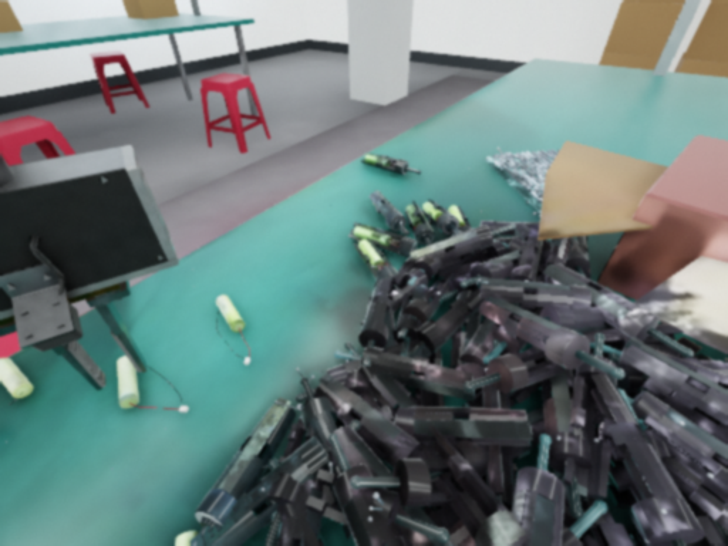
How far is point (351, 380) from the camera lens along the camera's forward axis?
0.996ft

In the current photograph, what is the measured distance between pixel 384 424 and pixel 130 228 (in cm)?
22.5

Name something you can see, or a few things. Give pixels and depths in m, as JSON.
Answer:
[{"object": "dark grey housing", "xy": [212, 504], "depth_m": 0.234}, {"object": "yellow green tube", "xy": [125, 373], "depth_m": 0.326}]

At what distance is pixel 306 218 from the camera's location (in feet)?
1.822

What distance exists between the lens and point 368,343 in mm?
326

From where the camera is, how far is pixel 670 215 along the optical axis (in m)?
0.353

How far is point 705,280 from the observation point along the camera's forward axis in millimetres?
329

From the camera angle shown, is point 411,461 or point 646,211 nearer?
point 411,461

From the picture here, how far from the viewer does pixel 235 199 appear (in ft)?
6.981

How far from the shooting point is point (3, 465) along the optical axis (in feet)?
0.916

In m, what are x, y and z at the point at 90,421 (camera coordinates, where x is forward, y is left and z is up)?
(0.306, 0.235, -0.127)

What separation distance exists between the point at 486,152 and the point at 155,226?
26.83 inches

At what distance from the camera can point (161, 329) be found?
0.385 metres

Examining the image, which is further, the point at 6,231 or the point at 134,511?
the point at 134,511

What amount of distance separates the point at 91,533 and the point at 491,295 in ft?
1.154

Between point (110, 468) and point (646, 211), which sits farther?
point (646, 211)

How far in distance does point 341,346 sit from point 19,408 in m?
0.290

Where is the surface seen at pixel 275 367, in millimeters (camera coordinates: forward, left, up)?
(347, 86, -92)
